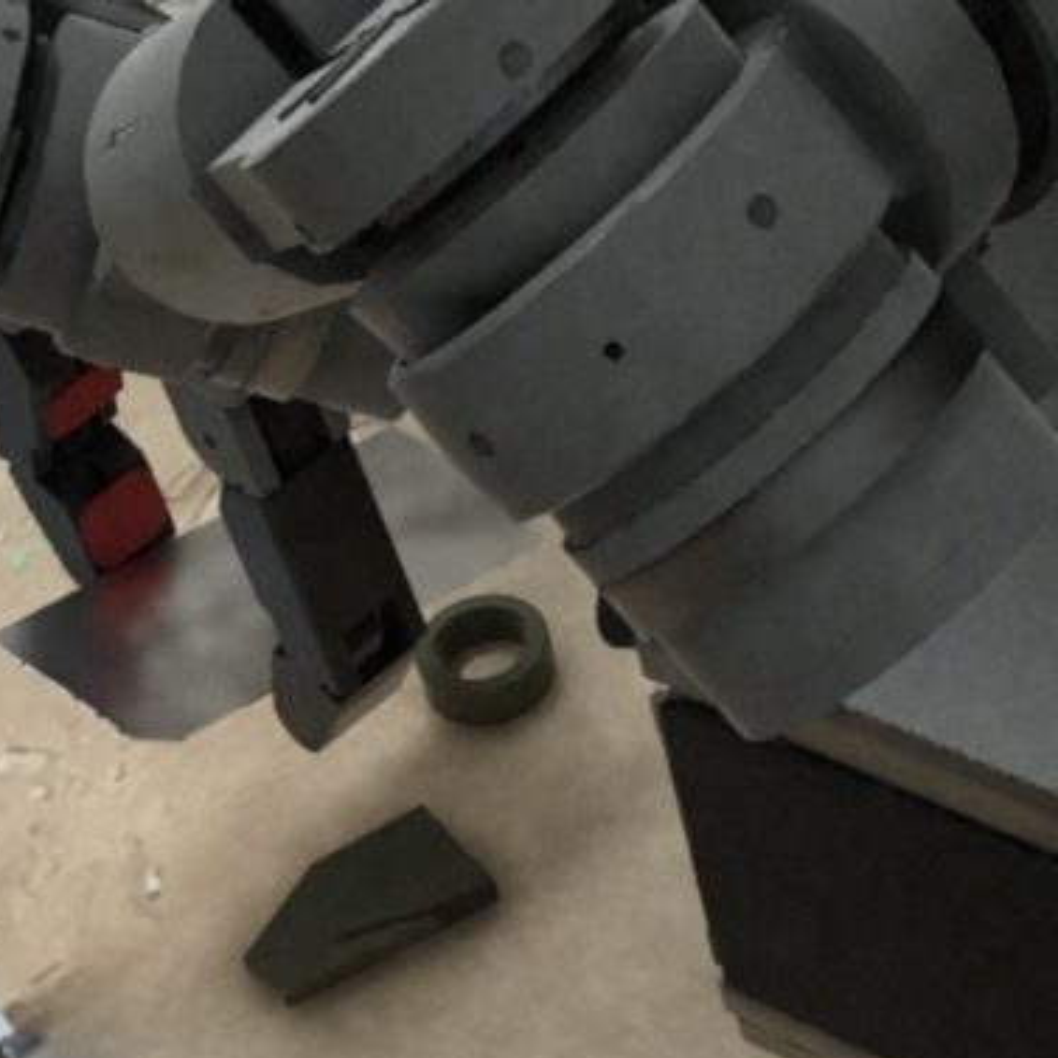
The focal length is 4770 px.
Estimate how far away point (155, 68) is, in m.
1.034
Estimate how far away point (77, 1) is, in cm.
123.8
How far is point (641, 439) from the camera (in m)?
0.890
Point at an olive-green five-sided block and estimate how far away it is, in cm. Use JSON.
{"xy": [394, 910], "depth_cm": 180.7}
